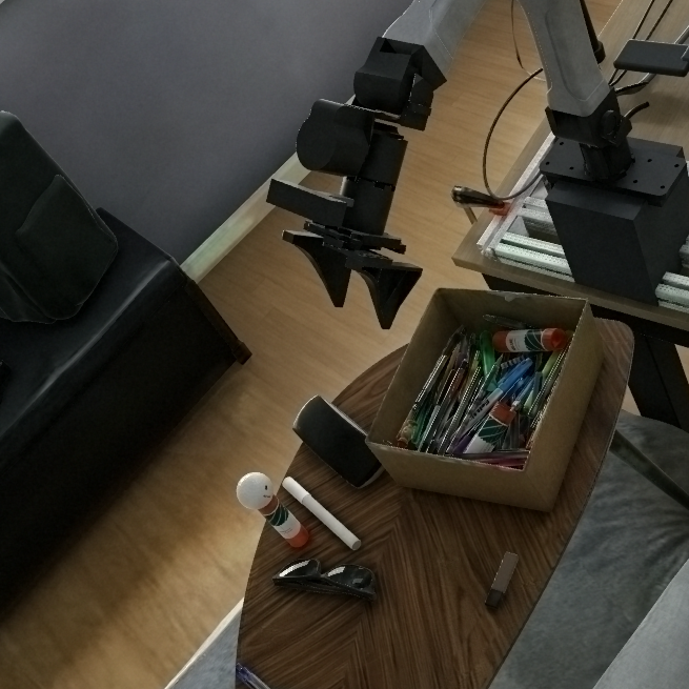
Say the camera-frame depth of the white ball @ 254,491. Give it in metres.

1.18 m

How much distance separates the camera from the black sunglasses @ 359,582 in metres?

1.19 m

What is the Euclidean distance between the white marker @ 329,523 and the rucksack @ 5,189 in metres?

1.44 m

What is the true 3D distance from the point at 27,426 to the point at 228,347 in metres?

0.59 m

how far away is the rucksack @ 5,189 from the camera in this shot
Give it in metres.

2.36 m

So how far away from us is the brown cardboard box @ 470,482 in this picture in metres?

1.18 m

